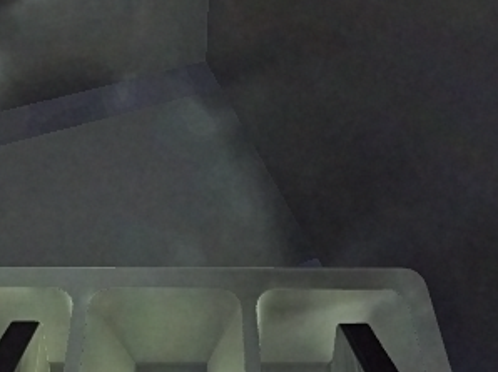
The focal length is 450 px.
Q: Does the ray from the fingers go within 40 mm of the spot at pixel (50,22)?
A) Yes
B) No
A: B
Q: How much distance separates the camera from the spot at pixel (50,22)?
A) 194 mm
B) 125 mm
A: A
